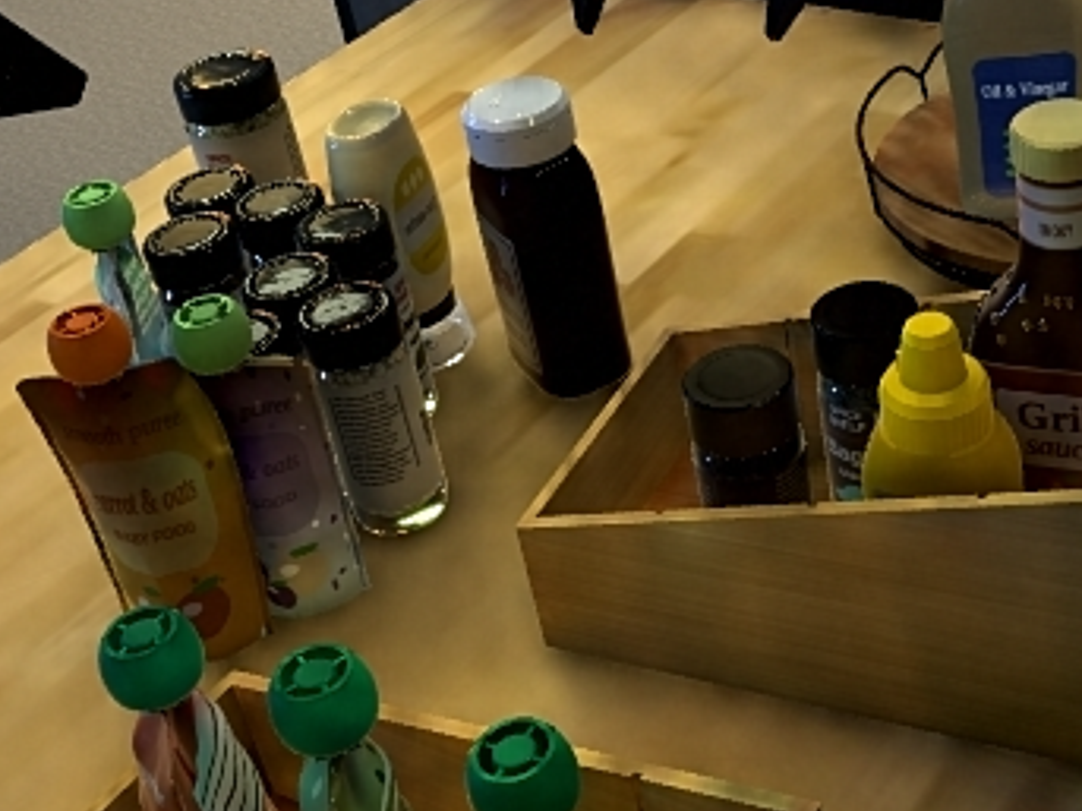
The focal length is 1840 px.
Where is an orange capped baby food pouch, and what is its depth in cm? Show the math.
Pixel: (162, 465)
Opposite edges: (92, 534), (236, 464)
Span in pixels = sqrt((236 - 92)^2 + (534 - 464)^2) = 160 px
Actual span ≈ 6.9 cm
Distance from the camera = focal length * actual span / span in pixels = 1840 * 6.9 / 160 = 79.3 cm
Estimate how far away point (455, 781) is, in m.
0.634
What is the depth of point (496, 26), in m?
1.311
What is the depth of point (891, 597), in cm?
67.3
